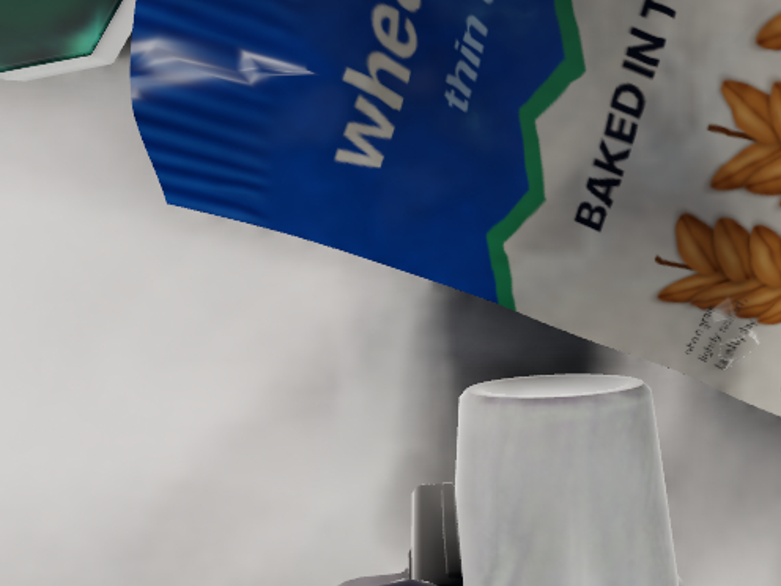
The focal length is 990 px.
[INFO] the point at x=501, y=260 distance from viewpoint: 16 centimetres.
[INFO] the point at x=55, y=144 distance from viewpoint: 18 centimetres.
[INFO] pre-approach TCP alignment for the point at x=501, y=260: Left: 2 centimetres and up: 4 centimetres.
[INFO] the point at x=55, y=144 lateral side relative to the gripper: Left.
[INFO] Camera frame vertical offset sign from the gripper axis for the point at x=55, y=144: Up.
